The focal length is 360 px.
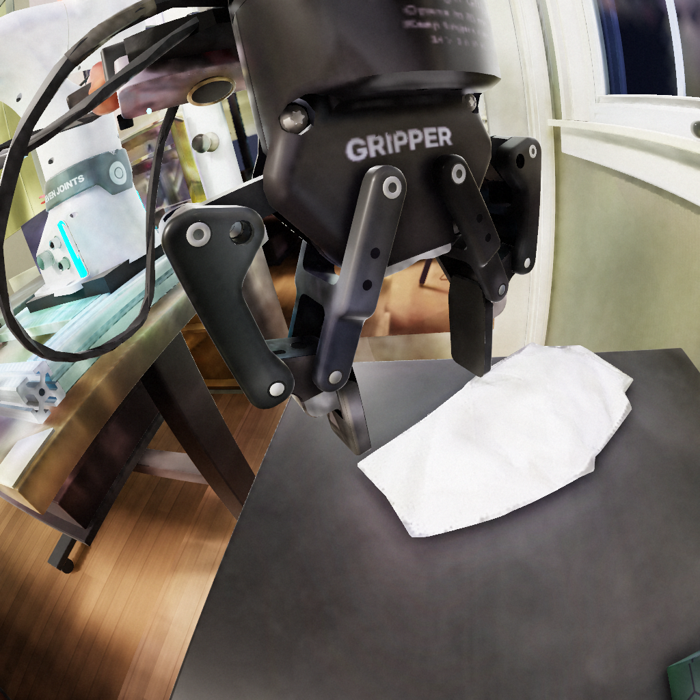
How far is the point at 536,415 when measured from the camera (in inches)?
8.21

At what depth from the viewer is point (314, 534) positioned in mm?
188

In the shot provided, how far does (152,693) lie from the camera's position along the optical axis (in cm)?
48.5

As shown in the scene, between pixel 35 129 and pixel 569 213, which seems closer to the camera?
pixel 35 129

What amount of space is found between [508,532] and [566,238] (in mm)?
837

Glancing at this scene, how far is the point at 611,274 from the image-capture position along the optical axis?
550mm

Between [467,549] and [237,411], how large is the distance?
126.0cm

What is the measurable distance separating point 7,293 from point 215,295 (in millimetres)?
90

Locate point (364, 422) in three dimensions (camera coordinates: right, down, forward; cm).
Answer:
(0.5, 2.6, 12.8)

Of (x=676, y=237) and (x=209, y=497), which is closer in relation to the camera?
(x=676, y=237)

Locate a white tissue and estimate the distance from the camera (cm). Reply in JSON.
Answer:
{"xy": [481, 451], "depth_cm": 19.9}

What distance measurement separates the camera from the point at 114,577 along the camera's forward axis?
0.763 m

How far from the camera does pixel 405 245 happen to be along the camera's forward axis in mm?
106

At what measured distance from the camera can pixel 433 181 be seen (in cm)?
9.9

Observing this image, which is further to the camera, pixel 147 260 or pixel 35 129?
pixel 35 129

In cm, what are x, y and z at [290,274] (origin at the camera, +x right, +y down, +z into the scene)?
(-18.4, -23.2, 108.8)

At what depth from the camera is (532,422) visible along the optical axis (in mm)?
207

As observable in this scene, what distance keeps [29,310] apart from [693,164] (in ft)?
2.897
